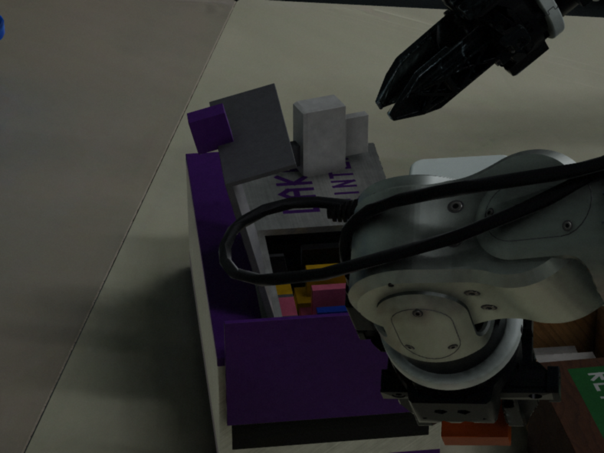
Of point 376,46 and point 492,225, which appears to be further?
point 376,46

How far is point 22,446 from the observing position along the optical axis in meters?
1.031

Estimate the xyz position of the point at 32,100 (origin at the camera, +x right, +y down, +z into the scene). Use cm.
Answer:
(-20.7, -9.7, 142.3)

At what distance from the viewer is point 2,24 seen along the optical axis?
1396 millimetres

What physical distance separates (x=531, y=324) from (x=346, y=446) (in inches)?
8.49

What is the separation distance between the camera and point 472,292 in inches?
27.61

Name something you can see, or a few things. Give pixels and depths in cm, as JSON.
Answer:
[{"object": "light grey block", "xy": [316, 153], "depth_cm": 113.2}]

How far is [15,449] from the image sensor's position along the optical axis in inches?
40.52

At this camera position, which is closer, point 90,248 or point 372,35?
point 90,248

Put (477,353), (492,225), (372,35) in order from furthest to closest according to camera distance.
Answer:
(372,35) → (477,353) → (492,225)

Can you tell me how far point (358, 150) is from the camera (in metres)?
1.151

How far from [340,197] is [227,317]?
0.491 feet

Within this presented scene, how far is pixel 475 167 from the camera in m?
0.832

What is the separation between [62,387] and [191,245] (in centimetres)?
13.7

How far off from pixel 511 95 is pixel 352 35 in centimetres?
16.9

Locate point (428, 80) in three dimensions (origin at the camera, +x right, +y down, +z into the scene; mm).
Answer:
(77, -89, 1127)

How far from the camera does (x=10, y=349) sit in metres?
1.118

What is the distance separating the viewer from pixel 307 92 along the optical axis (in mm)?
1436
